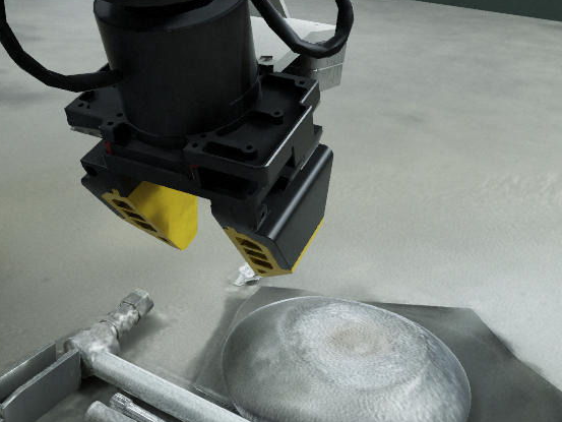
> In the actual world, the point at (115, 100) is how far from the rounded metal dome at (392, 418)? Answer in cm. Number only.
38.0
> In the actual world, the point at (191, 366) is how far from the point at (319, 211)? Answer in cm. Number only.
39.7
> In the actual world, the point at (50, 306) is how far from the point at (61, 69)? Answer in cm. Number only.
96.9
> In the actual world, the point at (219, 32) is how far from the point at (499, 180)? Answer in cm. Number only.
97.1
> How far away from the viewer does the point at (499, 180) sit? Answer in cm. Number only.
112.5
